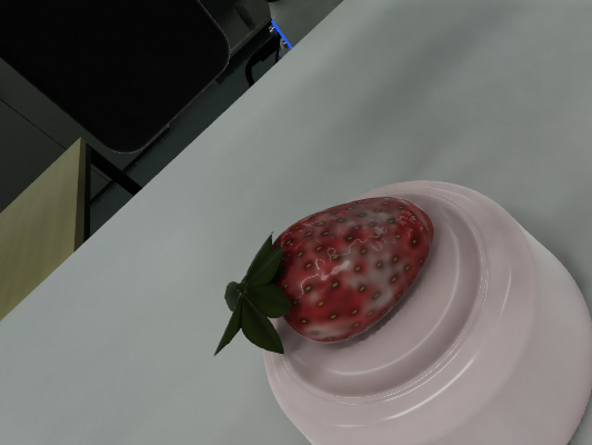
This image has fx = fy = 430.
**Question:** Does the surface at (515, 217) appear deeper in the image than the surface at (429, 363)? Reply YES or NO.
**Answer:** YES

**Question:** How far from the camera would you say the surface at (232, 243) is?
**Answer:** 304mm

**Question:** Is the surface at (381, 195) further away from the camera than the red strawberry seen at (340, 264)? Reply YES or NO.
**Answer:** YES

**Question:** How much more distant from the viewpoint is the surface at (283, 144) than the surface at (211, 317)?
**Answer:** 81mm

**Question:** Compute the depth of the surface at (208, 174) in camera coordinates.
**Answer:** 401mm

